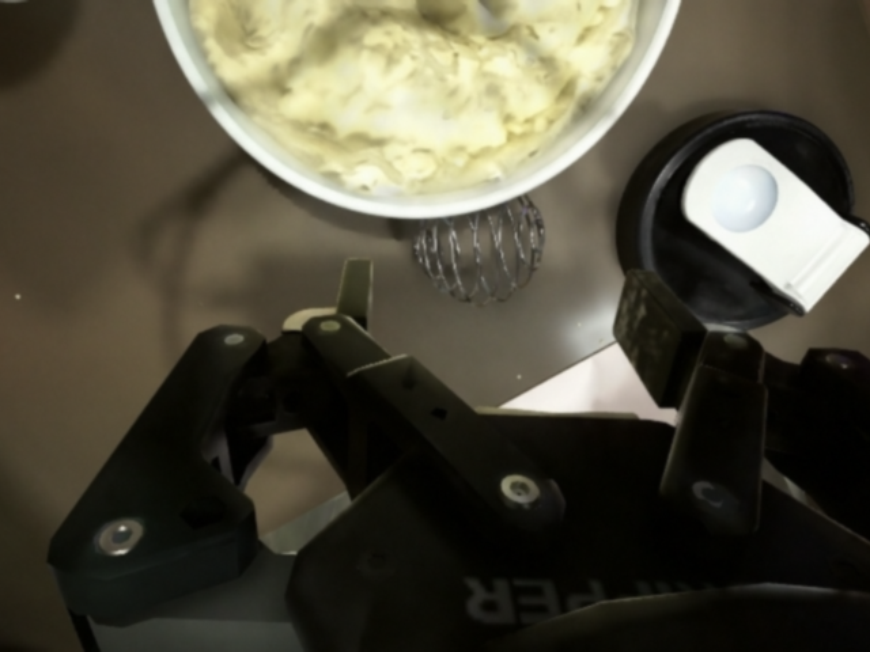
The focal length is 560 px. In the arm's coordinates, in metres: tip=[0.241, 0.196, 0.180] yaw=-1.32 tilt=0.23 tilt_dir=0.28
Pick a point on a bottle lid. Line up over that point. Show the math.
Bottle lid: pixel (733, 241)
Going straight down, the gripper lands at: (460, 243)
Gap right in the picture ≈ 0.098 m
Gap up in the picture ≈ 0.011 m
Picture right, in the arm's axes = (cos(yaw), sin(yaw)) = (cos(-1.32), sin(-1.32)) = (0.248, -0.969)
Picture up, in the arm's axes = (-sin(yaw), cos(yaw)) = (0.969, 0.248)
Move = gap right · picture right + gap up · picture up = 0.098 · (0.248, -0.969) + 0.011 · (0.969, 0.248) = (0.035, -0.092) m
Target = tip + move = (0.241, 0.196) + (0.035, -0.092) = (0.276, 0.104) m
Length of the move = √(0.035² + (-0.092)²) = 0.098 m
Lined up before moving (within 0.02 m)? 0.098 ≥ 0.02, so no
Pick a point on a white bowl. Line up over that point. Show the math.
White bowl: pixel (181, 38)
Going straight down, the gripper lands at: (460, 243)
Gap right in the picture ≈ -0.097 m
Gap up in the picture ≈ 0.068 m
Picture right, in the arm's axes = (cos(yaw), sin(yaw)) = (cos(-1.32), sin(-1.32)) = (0.248, -0.969)
Picture up, in the arm's axes = (-sin(yaw), cos(yaw)) = (0.969, 0.248)
Move = gap right · picture right + gap up · picture up = -0.097 · (0.248, -0.969) + 0.068 · (0.969, 0.248) = (0.042, 0.111) m
Target = tip + move = (0.241, 0.196) + (0.042, 0.111) = (0.283, 0.307) m
Length of the move = √(0.042² + 0.111²) = 0.119 m
Lined up before moving (within 0.02 m)? 0.119 ≥ 0.02, so no
